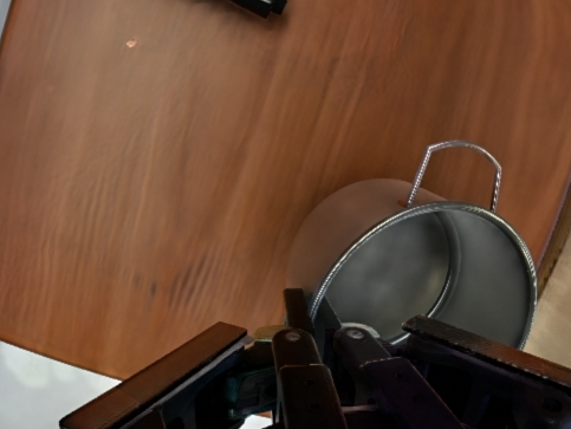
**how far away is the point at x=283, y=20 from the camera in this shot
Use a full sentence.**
The point at x=283, y=20 has a depth from the camera of 20.7 centimeters.

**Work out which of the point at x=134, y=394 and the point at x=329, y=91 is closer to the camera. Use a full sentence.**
Of the point at x=134, y=394 and the point at x=329, y=91, nearest the camera position is the point at x=134, y=394.

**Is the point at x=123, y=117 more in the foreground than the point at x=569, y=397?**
no

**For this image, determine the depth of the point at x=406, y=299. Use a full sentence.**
The z-distance from the camera to the point at x=406, y=299 is 22.1 centimeters.

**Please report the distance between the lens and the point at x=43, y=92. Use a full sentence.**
Relative to the camera, the point at x=43, y=92 sits at a depth of 20.0 centimeters.

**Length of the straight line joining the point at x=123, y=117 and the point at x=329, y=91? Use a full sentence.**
Going straight from the point at x=123, y=117 to the point at x=329, y=91 covers 10.4 centimeters.

